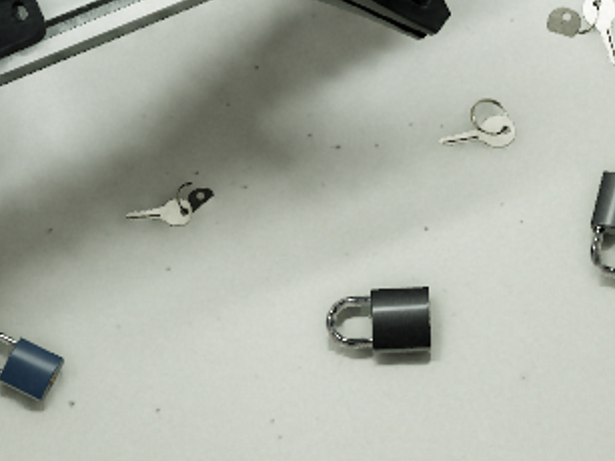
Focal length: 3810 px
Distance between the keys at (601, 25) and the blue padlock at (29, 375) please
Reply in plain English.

Estimated: 0.34 m.

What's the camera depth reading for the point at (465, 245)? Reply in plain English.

The point at (465, 245) sits about 1.91 m away.

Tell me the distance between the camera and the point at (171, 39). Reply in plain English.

Maybe 1.95 m.

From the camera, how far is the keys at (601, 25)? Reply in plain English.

I'd say 1.94 m.

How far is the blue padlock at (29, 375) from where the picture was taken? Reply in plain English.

Approximately 1.89 m.

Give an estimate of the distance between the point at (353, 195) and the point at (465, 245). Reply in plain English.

0.06 m

